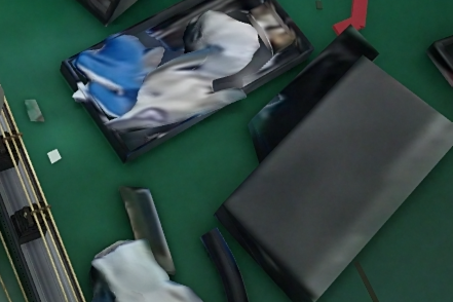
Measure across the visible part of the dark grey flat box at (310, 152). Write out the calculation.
True size ≈ 23.0 cm
Endpoints: (264, 107), (384, 223)
Apparent size = √((384 - 264)² + (223 - 107)²) = 167 px
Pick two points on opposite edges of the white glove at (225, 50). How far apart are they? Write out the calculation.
True size ≈ 10.5 cm
Endpoints: (185, 31), (249, 61)
Apparent size = √((249 - 185)² + (61 - 31)²) = 71 px
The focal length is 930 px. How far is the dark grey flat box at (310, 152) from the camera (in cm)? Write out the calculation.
Distance from the camera = focal length · true size / apparent size = 930 · 23.0 / 167 = 128.1 cm
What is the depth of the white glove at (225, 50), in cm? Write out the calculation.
Distance from the camera = focal length · true size / apparent size = 930 · 10.5 / 71 = 137.5 cm
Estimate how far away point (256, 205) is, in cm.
125.0
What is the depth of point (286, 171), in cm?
128.0
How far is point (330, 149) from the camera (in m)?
1.306
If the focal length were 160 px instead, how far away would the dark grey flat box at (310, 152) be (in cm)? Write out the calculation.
Distance from the camera = focal length · true size / apparent size = 160 · 23.0 / 167 = 22.0 cm
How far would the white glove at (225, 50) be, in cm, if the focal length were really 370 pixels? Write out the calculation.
Distance from the camera = focal length · true size / apparent size = 370 · 10.5 / 71 = 54.7 cm
